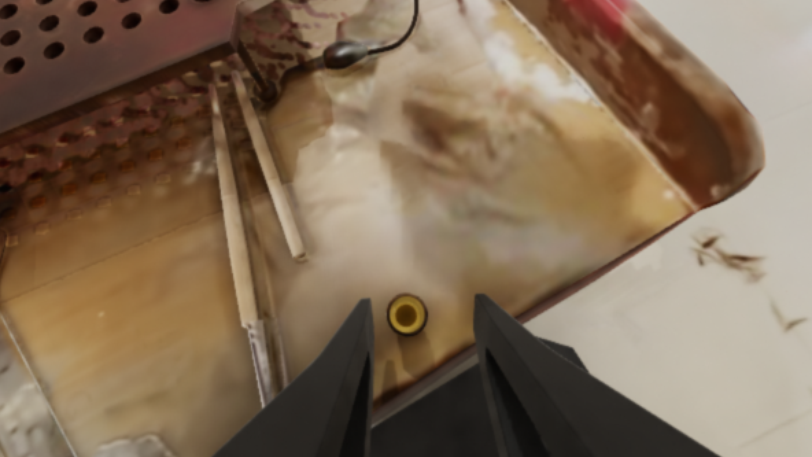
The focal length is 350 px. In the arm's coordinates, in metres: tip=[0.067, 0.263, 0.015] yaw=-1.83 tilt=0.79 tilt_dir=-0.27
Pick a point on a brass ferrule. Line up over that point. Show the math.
Brass ferrule: pixel (409, 313)
Where the gripper would land: (419, 313)
Error right in the picture ≈ -0.003 m
Error up in the picture ≈ 0.000 m
Picture right, in the arm's axes = (cos(yaw), sin(yaw)) = (cos(-1.83), sin(-1.83)) = (-0.256, -0.967)
Picture up, in the arm's axes = (-sin(yaw), cos(yaw)) = (0.967, -0.256)
Move = error right * picture right + error up * picture up = -0.003 * (-0.256, -0.967) + 0.000 * (0.967, -0.256) = (0.001, 0.003) m
Target = tip + move = (0.067, 0.263) + (0.001, 0.003) = (0.068, 0.266) m
Distance to move = sqrt(0.001^2 + 0.003^2) = 0.003 m
Lined up before moving (within 0.02 m)? 0.003 < 0.02, so yes
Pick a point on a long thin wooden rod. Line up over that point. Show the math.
Long thin wooden rod: pixel (231, 205)
Where the gripper would land: (419, 313)
Error right in the picture ≈ -0.081 m
Error up in the picture ≈ 0.050 m
Picture right, in the arm's axes = (cos(yaw), sin(yaw)) = (cos(-1.83), sin(-1.83)) = (-0.256, -0.967)
Picture up, in the arm's axes = (-sin(yaw), cos(yaw)) = (0.967, -0.256)
Move = error right * picture right + error up * picture up = -0.081 * (-0.256, -0.967) + 0.050 * (0.967, -0.256) = (0.069, 0.066) m
Target = tip + move = (0.067, 0.263) + (0.069, 0.066) = (0.136, 0.329) m
Distance to move = sqrt(0.069^2 + 0.066^2) = 0.095 m
Lined up before moving (within 0.02 m)? 0.095 >= 0.02, so no
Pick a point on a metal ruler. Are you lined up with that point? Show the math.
Metal ruler: pixel (19, 409)
Where the gripper would land: (419, 313)
Error right in the picture ≈ -0.158 m
Error up in the picture ≈ -0.029 m
Picture right, in the arm's axes = (cos(yaw), sin(yaw)) = (cos(-1.83), sin(-1.83)) = (-0.256, -0.967)
Picture up, in the arm's axes = (-sin(yaw), cos(yaw)) = (0.967, -0.256)
Move = error right * picture right + error up * picture up = -0.158 * (-0.256, -0.967) + (-0.029) * (0.967, -0.256) = (0.012, 0.160) m
Target = tip + move = (0.067, 0.263) + (0.012, 0.160) = (0.079, 0.423) m
Distance to move = sqrt(0.012^2 + 0.160^2) = 0.160 m
Lined up (within 0.02 m)? 0.160 >= 0.02, so no
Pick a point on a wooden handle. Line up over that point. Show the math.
Wooden handle: pixel (279, 199)
Where the gripper would land: (419, 313)
Error right in the picture ≈ -0.059 m
Error up in the picture ≈ 0.052 m
Picture right, in the arm's axes = (cos(yaw), sin(yaw)) = (cos(-1.83), sin(-1.83)) = (-0.256, -0.967)
Picture up, in the arm's axes = (-sin(yaw), cos(yaw)) = (0.967, -0.256)
Move = error right * picture right + error up * picture up = -0.059 * (-0.256, -0.967) + 0.052 * (0.967, -0.256) = (0.065, 0.044) m
Target = tip + move = (0.067, 0.263) + (0.065, 0.044) = (0.132, 0.307) m
Distance to move = sqrt(0.065^2 + 0.044^2) = 0.078 m
Lined up before moving (within 0.02 m)? 0.078 >= 0.02, so no
